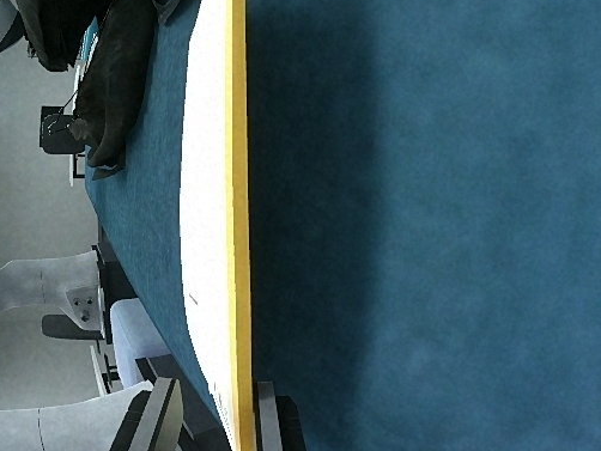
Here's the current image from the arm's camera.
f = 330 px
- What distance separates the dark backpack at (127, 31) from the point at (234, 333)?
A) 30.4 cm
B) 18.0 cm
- A
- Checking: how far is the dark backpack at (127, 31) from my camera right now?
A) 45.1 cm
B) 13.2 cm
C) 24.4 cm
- C
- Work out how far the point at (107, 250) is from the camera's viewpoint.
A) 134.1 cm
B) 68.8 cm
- B
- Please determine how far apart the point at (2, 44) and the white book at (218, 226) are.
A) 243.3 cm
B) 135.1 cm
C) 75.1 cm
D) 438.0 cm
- C
